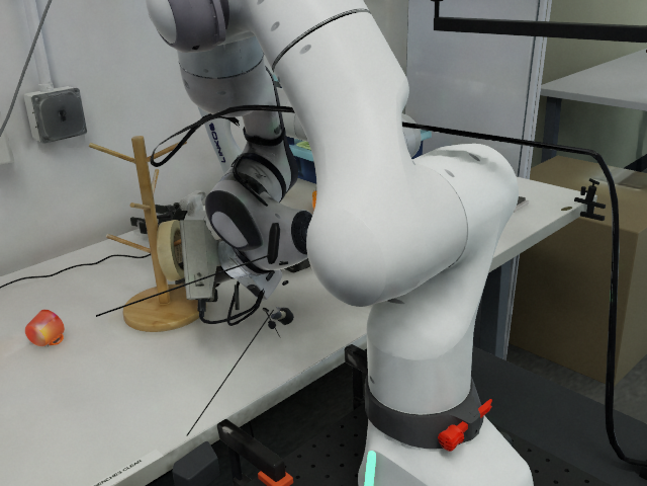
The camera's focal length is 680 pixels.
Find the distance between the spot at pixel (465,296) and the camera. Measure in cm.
67 centimeters

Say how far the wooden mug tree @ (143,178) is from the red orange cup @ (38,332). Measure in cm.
33 centimeters

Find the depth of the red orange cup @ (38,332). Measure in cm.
122 centimeters

